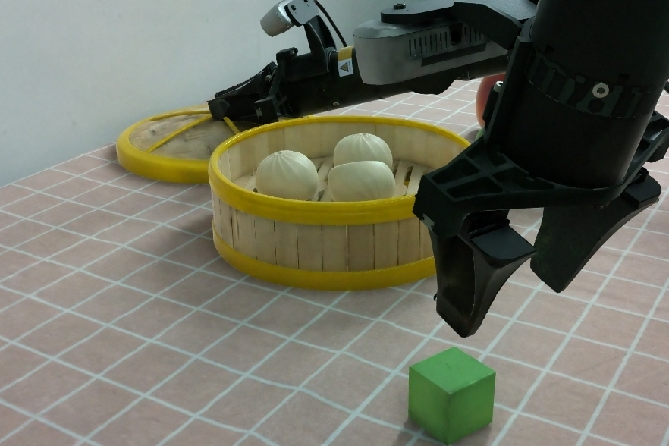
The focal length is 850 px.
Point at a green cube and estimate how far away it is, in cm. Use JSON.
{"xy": [438, 397], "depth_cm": 44.9}
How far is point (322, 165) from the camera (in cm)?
77.5
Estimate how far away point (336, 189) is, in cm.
65.3
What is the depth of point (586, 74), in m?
0.311
